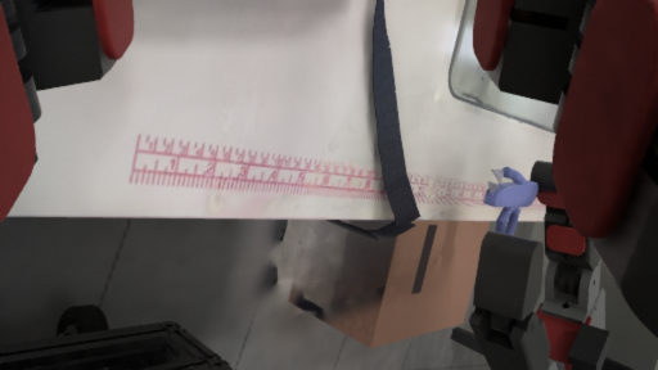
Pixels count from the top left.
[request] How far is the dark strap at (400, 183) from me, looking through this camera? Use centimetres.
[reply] Somewhere near 44.1 cm.
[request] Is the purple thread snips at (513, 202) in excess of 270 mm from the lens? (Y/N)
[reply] Y
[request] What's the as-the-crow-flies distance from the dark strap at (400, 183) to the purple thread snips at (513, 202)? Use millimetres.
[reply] About 89 mm.
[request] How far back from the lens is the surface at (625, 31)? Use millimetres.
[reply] Looks like 72 mm.
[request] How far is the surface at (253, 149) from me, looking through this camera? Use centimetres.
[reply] Approximately 33.9 cm.
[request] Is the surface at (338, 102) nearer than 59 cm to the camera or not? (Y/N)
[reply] Y
